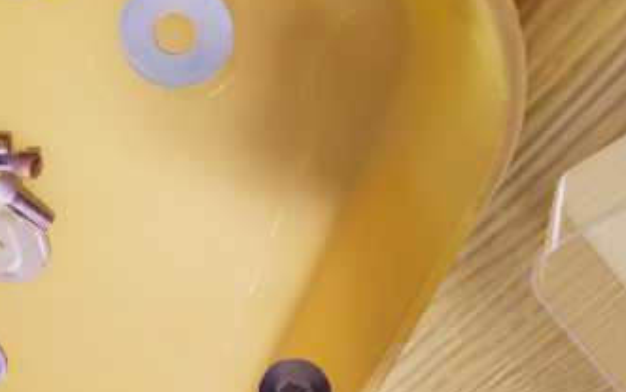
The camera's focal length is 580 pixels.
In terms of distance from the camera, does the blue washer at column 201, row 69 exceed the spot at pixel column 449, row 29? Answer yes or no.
Yes.

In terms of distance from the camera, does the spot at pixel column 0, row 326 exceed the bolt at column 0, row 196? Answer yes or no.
Yes.

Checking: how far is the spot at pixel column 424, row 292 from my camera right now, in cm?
13 cm.

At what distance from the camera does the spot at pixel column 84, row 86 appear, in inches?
7 in.

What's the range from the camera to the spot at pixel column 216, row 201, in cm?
19 cm.

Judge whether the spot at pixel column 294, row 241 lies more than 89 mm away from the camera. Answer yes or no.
Yes.

